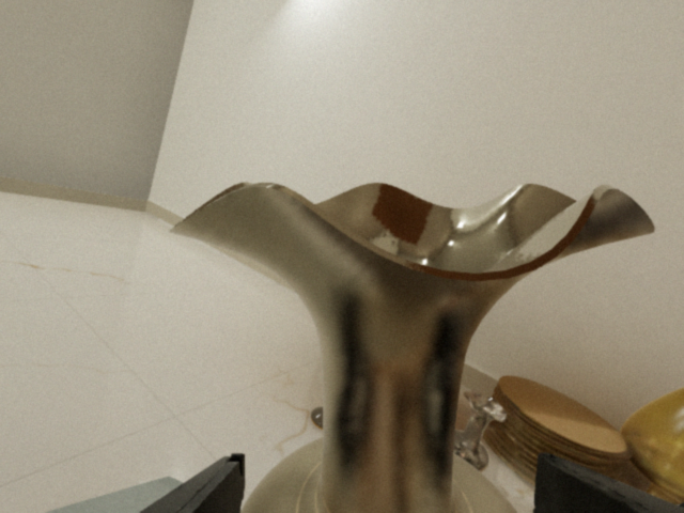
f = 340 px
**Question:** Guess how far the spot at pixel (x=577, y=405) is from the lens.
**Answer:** 1.019 metres

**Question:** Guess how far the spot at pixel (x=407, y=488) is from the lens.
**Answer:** 0.067 metres

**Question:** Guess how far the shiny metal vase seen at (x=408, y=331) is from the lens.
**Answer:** 0.054 metres

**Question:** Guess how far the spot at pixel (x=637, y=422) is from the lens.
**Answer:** 0.894 metres

